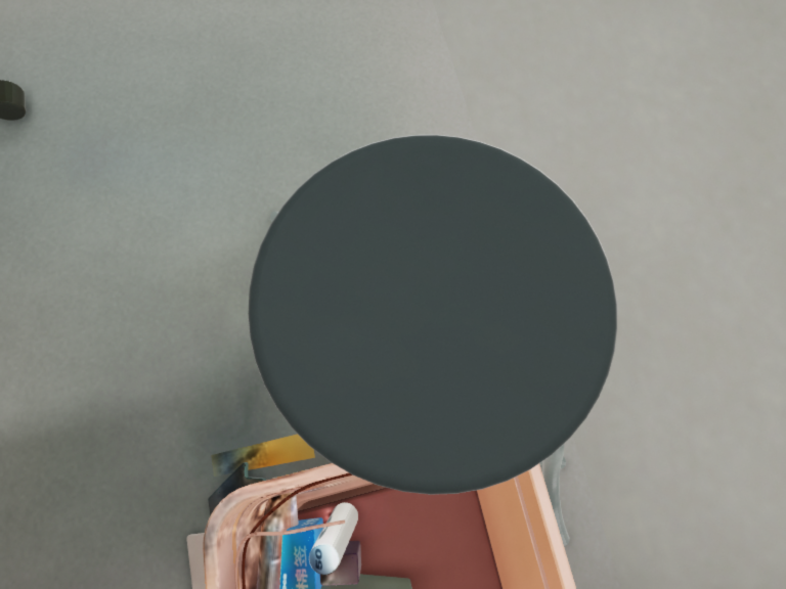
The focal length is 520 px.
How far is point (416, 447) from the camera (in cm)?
38.1
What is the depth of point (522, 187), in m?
0.44
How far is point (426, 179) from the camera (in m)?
0.44
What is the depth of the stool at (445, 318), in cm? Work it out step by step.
True span ≈ 29.1 cm
Opposite edges: (256, 257), (608, 371)
Apparent span = √((608 - 256)² + (371 - 257)²) = 370 px
Distance from the camera = focal length · true span / apparent span = 520 · 29.1 / 370 = 40.9 cm
